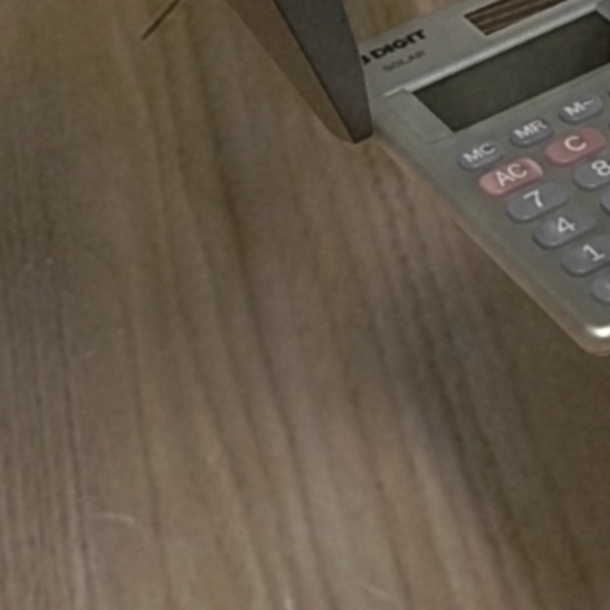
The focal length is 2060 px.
Which is nearest the camera out of point [581, 206] and point [260, 221]?
Point [581, 206] sits closer.

Tell me how far it is between point [451, 175] and point [109, 287].
My estimate is 15.0 cm.

At what distance from the camera does point [99, 431] appear?
Close to 42.7 cm.

How far is point [260, 221] to point [341, 347]?
~4.6 cm

Let me check the distance from point [547, 162] to point [581, 206].
My estimate is 1.2 cm.

So how far away from us is point [341, 347] in this picture?
42.4 cm from the camera.

For this image, is point [109, 287] less than 20 cm away from the camera? Reply YES or NO.
NO

I'd like the distance from the camera to point [451, 175].
Its depth is about 32.2 cm.

